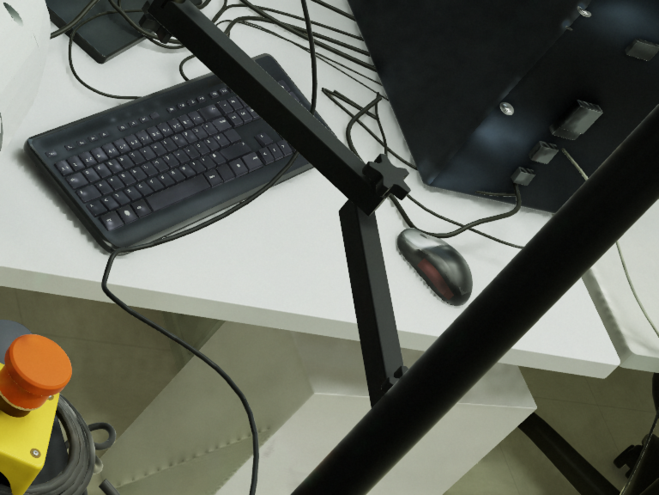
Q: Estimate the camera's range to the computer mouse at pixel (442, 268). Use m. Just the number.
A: 2.07
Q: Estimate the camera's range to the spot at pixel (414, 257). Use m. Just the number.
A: 2.09
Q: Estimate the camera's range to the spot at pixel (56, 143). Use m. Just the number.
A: 1.85
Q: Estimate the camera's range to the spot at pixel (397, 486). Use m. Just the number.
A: 2.53
